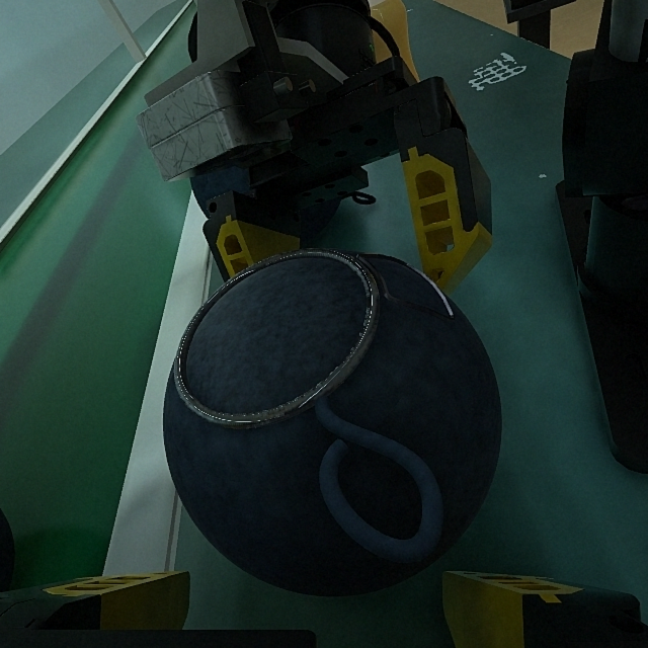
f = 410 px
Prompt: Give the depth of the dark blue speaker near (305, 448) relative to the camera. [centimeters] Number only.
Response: 11

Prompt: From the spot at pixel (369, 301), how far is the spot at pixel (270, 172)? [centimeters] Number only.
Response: 14

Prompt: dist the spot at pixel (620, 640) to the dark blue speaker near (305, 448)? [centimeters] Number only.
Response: 7

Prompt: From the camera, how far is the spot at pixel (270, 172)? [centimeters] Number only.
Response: 23

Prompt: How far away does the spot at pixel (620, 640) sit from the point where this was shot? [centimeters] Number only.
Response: 8

